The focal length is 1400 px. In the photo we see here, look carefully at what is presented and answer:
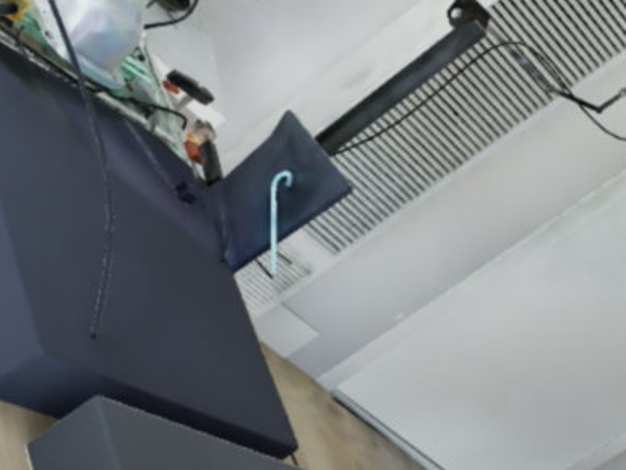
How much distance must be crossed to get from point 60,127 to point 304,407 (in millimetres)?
2249

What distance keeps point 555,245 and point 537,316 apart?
0.26 metres

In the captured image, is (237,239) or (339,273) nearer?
(237,239)

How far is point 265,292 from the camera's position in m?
3.38

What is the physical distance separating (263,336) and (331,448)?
0.34 metres

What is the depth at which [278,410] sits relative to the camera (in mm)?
1562

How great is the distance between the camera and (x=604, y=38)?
305.1 cm

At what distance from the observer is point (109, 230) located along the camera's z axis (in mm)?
1382

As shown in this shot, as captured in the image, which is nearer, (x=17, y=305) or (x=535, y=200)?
(x=17, y=305)

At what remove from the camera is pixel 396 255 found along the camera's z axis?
3593mm

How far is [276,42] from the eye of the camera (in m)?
3.10

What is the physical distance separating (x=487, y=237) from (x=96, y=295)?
2343 mm

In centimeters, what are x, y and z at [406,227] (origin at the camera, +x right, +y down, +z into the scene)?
(23.7, -1.8, 353.6)

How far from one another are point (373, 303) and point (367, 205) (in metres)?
0.51

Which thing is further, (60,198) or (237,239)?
(237,239)

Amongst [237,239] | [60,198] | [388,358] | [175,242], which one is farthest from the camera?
[388,358]

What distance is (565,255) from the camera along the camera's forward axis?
3692 mm

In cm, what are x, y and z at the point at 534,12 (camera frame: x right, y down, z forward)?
(47.4, -47.8, 297.4)

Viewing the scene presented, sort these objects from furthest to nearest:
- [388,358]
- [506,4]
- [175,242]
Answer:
1. [388,358]
2. [506,4]
3. [175,242]

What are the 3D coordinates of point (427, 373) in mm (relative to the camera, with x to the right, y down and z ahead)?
(320, 388, 3905)

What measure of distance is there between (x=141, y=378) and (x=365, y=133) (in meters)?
1.84

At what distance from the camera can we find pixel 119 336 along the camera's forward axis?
135.1cm

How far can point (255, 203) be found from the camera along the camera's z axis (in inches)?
68.78
